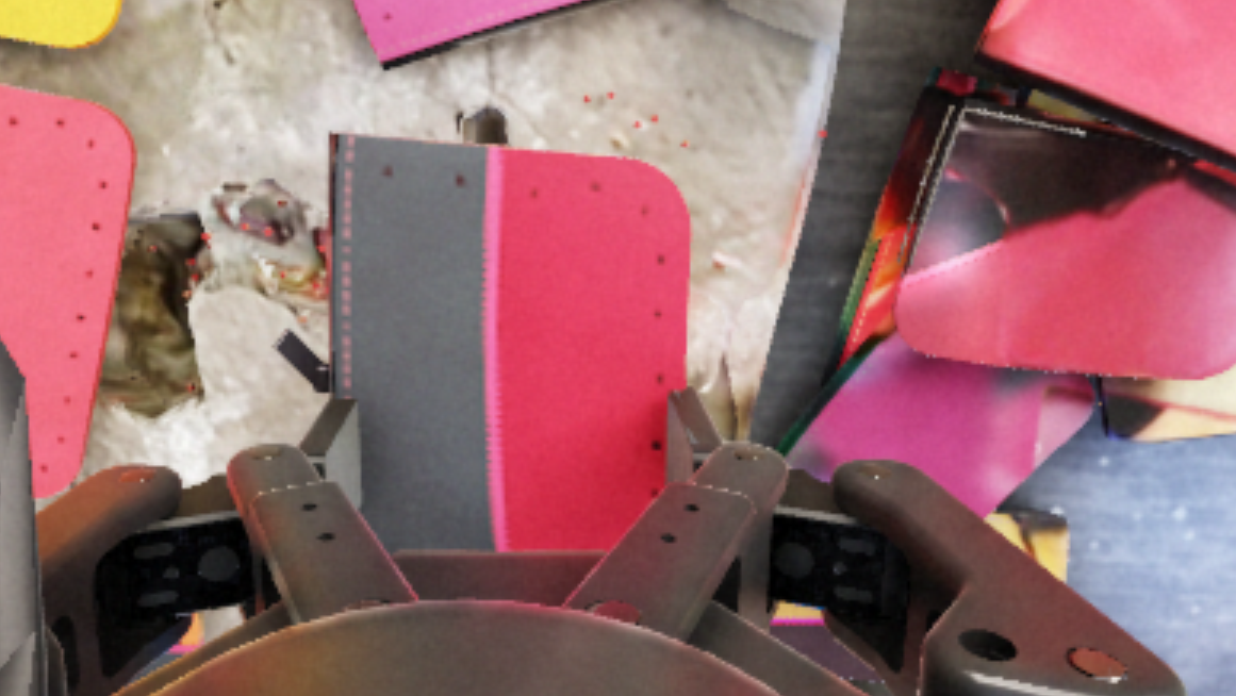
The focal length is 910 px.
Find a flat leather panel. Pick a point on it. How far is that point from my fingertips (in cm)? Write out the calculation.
Where the fingertips would meet: pixel (515, 422), depth ≈ 19.7 cm
Flat leather panel: pixel (1033, 196), depth ≈ 24.6 cm
Ahead = object depth - fingertip depth = 24.6 - 19.7 = 4.9 cm
Right of the fingertips ≈ 13.9 cm
Down from the fingertips ≈ -5.4 cm
Straight-line distance = √(ahead² + right² + down²) = √(4.9² + 13.9² + (-5.4)²) = 15.7 cm
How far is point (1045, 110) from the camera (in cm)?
24.4
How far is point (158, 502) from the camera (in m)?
0.135
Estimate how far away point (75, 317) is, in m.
0.245
